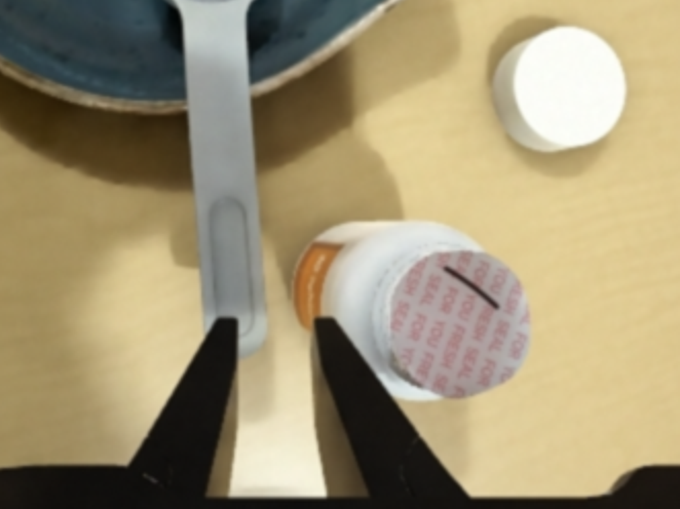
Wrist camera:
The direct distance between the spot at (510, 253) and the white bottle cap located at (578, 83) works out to 67 mm.
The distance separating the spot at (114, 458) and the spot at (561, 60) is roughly 213 mm.
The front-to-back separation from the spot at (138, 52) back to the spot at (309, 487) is 36 mm.
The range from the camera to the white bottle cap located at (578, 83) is 268 mm.
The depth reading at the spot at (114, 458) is 245 mm.
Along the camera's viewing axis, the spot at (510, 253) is 282 mm out.
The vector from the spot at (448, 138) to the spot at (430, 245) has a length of 94 mm.
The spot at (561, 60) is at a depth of 266 mm.
